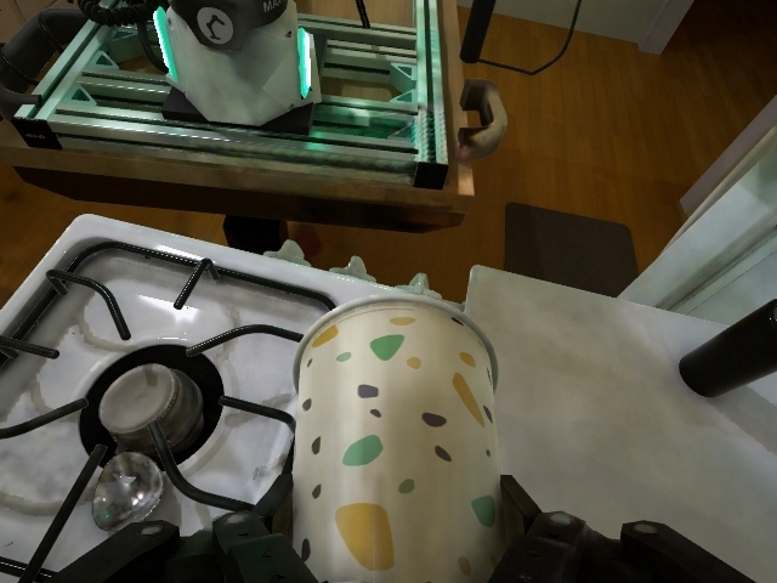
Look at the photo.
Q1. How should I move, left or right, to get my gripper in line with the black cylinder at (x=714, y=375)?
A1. Right

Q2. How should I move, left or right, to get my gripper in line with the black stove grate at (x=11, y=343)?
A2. Left

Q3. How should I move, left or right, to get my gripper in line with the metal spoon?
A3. Left

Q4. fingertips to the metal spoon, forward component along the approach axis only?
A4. About 13.7 cm

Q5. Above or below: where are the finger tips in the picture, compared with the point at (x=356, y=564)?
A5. Above

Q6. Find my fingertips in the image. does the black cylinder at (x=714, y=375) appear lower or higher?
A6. Higher

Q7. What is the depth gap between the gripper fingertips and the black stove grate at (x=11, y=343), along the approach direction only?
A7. About 13.5 cm

